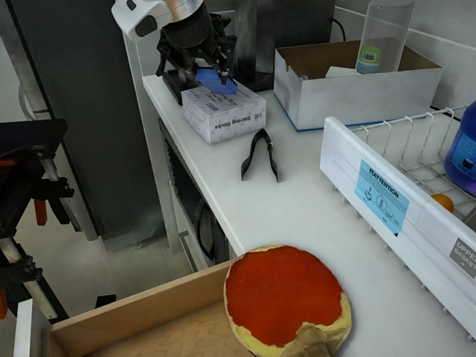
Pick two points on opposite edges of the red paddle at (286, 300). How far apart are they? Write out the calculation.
Real span: about 15.2 cm
Edges: (224, 300), (348, 300)
Span in pixels = 348 - 224 = 124 px
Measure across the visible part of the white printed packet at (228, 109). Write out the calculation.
Real span: about 19.0 cm
Edges: (187, 120), (265, 100)
Span in pixels = sqrt((265 - 187)^2 + (120 - 100)^2) = 81 px
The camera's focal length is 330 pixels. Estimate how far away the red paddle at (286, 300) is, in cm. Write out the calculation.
Depth = focal length * real span / span in pixels = 330 * 15.2 / 124 = 40.5 cm
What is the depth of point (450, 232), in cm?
34.1
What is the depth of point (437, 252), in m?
0.37
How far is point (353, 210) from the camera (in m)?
0.55
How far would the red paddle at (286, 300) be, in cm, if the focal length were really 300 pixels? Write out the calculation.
Depth = focal length * real span / span in pixels = 300 * 15.2 / 124 = 36.8 cm
